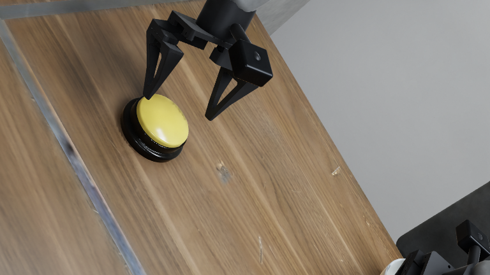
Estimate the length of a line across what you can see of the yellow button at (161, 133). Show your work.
Actual size ≈ 8.7 cm
Edge pixels: (129, 101), (180, 152)
Apparent size = sqrt((180 - 129)^2 + (152 - 101)^2) = 72 px
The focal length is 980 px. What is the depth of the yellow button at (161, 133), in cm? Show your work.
Distance = focal length * actual size / apparent size = 980 * 8.7 / 72 = 118.4 cm
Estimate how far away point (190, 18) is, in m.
1.14
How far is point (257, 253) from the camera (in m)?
1.21
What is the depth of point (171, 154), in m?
1.18
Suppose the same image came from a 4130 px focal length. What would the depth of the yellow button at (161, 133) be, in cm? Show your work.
Distance = focal length * actual size / apparent size = 4130 * 8.7 / 72 = 499.0 cm
